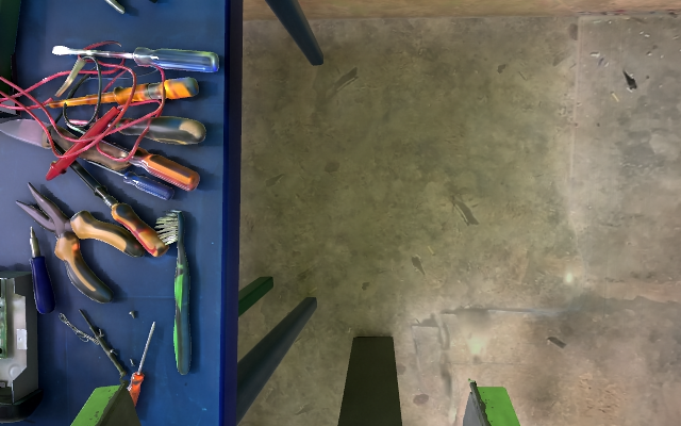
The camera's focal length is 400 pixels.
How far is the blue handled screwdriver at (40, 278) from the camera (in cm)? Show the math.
Actual span ~ 9.7 cm
Edge pixels: (30, 234), (48, 313)
Span in pixels = sqrt((48 - 30)**2 + (313 - 234)**2) = 81 px
Depth = focal length * actual span / span in pixels = 400 * 9.7 / 81 = 47.9 cm
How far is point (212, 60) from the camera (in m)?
0.45
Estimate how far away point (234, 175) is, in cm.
49.0
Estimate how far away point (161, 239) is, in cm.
46.5
